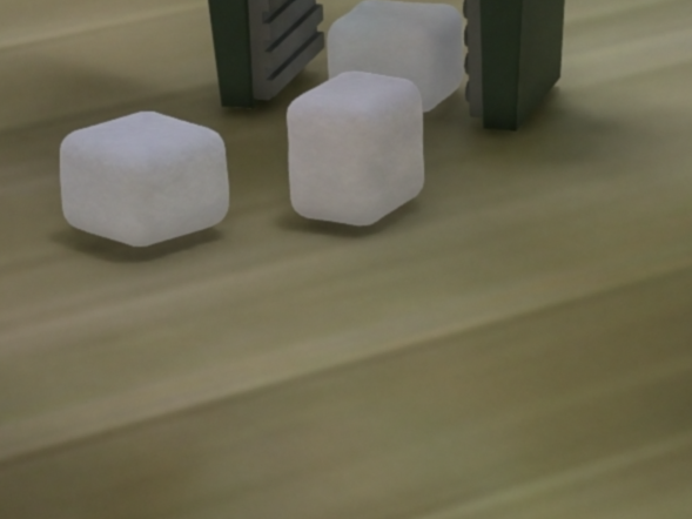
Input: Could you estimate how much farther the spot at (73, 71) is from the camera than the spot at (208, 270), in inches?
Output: 3.4
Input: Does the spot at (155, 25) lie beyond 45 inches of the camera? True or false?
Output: False.
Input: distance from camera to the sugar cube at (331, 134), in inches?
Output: 16.8
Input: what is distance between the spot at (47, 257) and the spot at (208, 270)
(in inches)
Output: 0.8
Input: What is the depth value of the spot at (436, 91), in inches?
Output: 18.8
